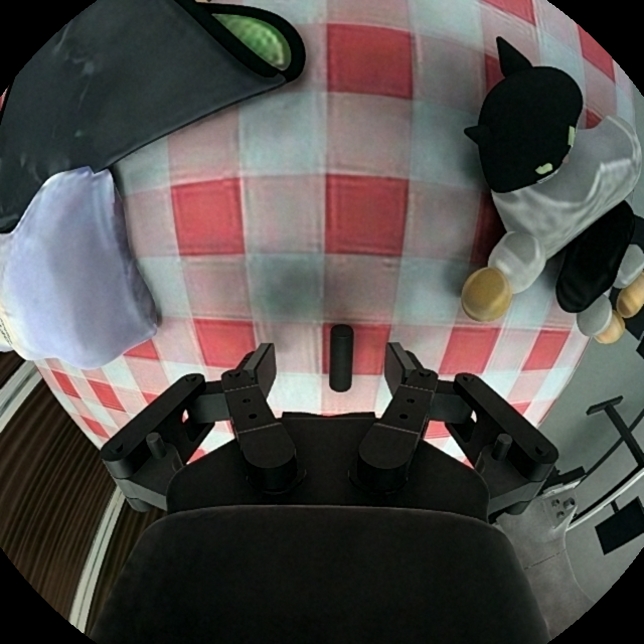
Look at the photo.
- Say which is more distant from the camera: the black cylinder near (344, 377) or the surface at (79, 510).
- the surface at (79, 510)
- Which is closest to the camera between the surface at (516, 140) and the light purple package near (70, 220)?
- the surface at (516, 140)
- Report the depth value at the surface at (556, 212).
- 8.2 cm
